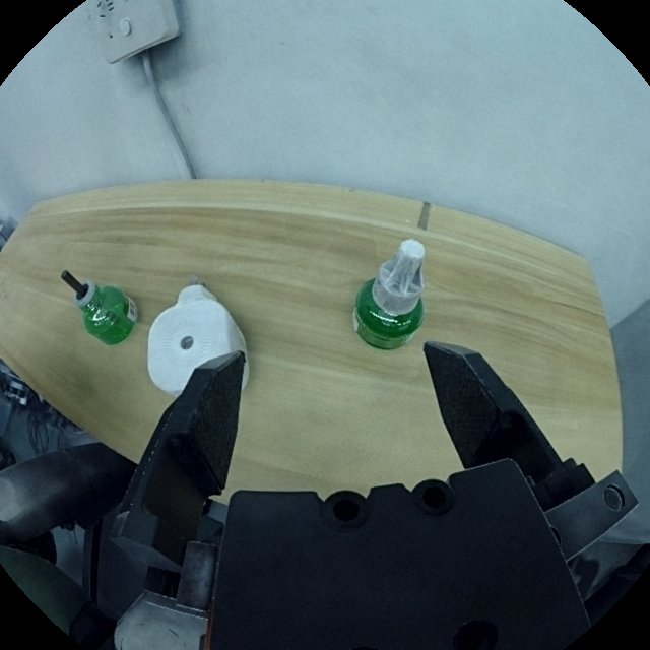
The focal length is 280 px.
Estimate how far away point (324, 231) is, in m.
0.23
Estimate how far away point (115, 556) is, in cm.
52.5
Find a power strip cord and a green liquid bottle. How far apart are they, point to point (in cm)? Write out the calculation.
Power strip cord: pixel (191, 171), depth ≈ 27.6 cm
Green liquid bottle: pixel (366, 320), depth ≈ 16.4 cm
Offset in the image plane ≈ 26.3 cm
Depth offset = 27.6 - 16.4 = 11.2 cm
Total distance = sqrt(offset in the image plane^2 + depth offset^2) = sqrt(26.3^2 + 11.2^2) = 28.6 cm
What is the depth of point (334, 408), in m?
0.17
